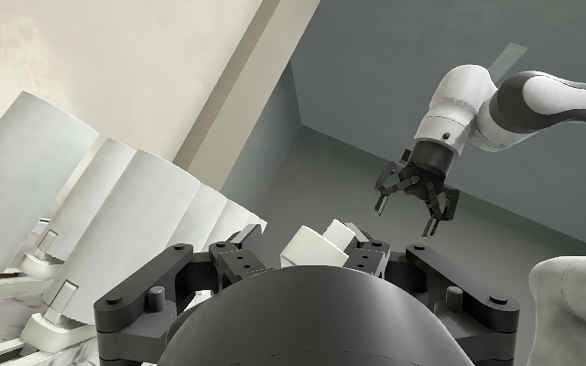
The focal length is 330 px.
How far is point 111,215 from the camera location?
0.313 meters

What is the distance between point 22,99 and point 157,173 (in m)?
0.140

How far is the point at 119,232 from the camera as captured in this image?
0.309 meters

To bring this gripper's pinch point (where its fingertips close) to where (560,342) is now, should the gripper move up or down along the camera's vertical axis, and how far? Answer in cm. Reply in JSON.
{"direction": "down", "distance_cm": 21.9}

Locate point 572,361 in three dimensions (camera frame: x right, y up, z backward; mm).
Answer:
(424, -271, -499)

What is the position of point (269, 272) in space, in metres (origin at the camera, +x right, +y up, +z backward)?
(-0.005, -0.019, -0.071)

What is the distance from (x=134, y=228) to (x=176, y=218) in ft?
0.141

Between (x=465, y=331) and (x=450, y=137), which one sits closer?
(x=465, y=331)

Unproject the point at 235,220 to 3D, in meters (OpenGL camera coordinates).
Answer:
(-0.112, -0.073, -0.644)

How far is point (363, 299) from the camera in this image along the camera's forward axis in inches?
2.32

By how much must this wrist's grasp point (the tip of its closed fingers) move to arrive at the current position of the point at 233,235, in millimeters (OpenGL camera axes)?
(-38, 5, 14)

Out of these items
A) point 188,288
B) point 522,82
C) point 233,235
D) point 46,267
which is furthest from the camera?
point 522,82

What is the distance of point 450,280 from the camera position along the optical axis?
12.0cm

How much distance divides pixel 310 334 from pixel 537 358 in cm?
68.6

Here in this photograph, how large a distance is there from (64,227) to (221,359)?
0.459 meters

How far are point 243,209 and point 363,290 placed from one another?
60.2 cm

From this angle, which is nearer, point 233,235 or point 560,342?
point 233,235

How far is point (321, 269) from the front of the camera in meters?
0.069

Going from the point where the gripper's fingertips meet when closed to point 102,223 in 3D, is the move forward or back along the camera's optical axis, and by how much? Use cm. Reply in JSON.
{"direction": "forward", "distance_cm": 11.2}

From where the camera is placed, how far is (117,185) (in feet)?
1.077

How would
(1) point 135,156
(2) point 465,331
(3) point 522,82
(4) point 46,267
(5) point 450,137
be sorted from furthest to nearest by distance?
(5) point 450,137, (3) point 522,82, (4) point 46,267, (1) point 135,156, (2) point 465,331

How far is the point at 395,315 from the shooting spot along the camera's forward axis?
0.057m

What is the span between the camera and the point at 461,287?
0.115 metres

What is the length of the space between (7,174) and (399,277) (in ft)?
1.118

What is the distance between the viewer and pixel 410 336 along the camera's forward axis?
5.1 cm

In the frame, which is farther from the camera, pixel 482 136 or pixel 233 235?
pixel 482 136

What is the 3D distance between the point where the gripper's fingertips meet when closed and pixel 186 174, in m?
0.186
